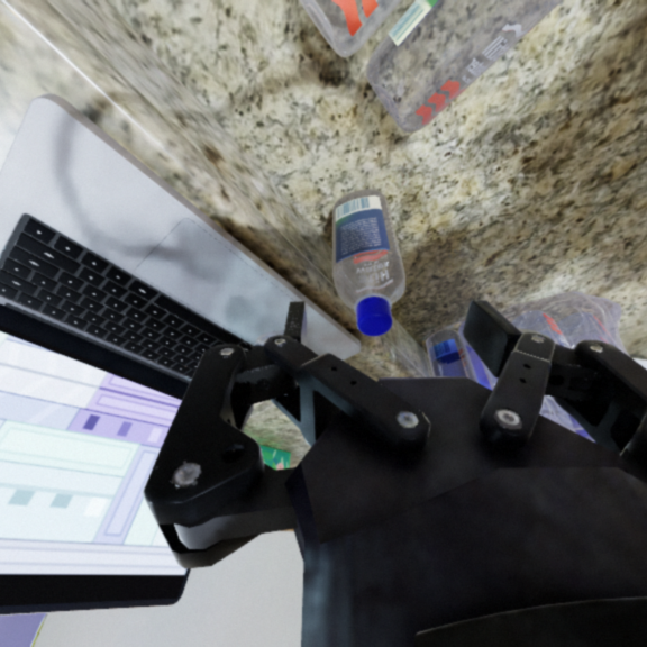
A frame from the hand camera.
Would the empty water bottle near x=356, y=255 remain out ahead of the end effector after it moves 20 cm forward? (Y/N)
N
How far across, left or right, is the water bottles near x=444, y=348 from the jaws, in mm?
right 163
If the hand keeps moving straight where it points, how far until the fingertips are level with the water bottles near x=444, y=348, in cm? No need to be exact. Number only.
26
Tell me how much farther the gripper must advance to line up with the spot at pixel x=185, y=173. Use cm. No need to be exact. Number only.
9
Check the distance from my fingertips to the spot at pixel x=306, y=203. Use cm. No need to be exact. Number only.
23
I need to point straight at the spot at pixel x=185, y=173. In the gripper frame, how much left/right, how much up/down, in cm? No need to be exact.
left 13 and up 7
